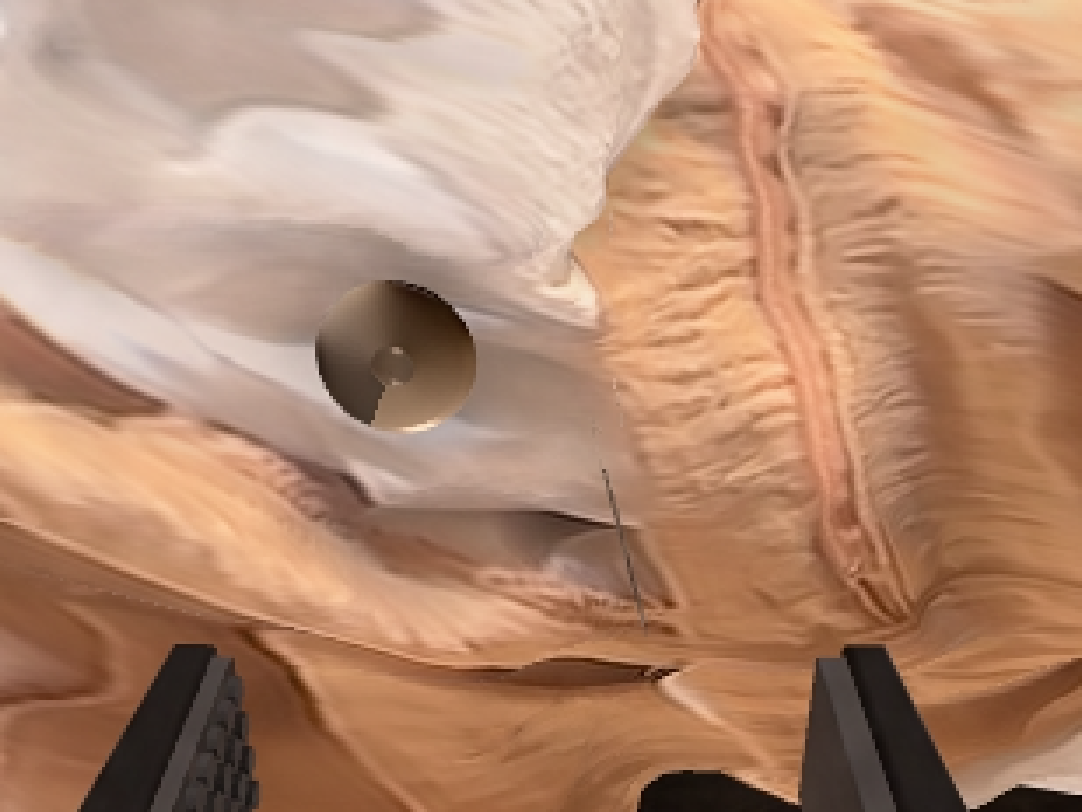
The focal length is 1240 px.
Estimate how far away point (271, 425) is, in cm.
18.8
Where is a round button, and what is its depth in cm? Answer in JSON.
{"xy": [386, 337], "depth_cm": 16.8}
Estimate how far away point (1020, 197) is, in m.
0.171
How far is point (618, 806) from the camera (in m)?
0.252
